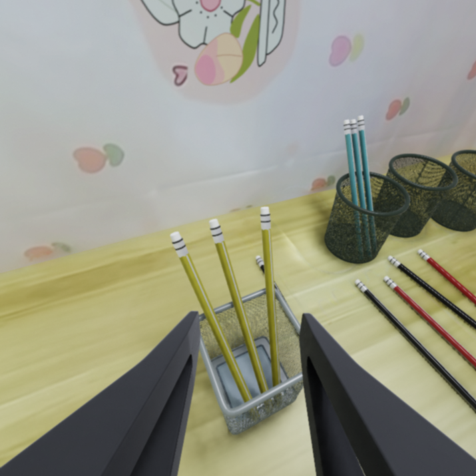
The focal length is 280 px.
In this image, is the round mesh holder at (403, 221) less than 29 in from the tips of the fingers? Yes or no? -> Yes
how to center the jaws on the grey square mesh pen holder at (216, 373)? left or right, up or down, how much -> Before approaching the grey square mesh pen holder at (216, 373), the arm must first move 1.4 in to the left and 6.8 in down.
would 2 in of forward travel leave the gripper short of the grey square mesh pen holder at (216, 373)
Yes or no? -> Yes
Checking alignment with the black pencil at (434, 361): does the arm go left or right? -> With the gripper as reference, the black pencil at (434, 361) sits to the right.
In the wrist camera's image, what's the vertical gap between the red pencil at (469, 357) and the gripper's pointing direction? -> The up/down offset of the red pencil at (469, 357) from the tool axis, in the gripper's frame, is 6.8 in down.
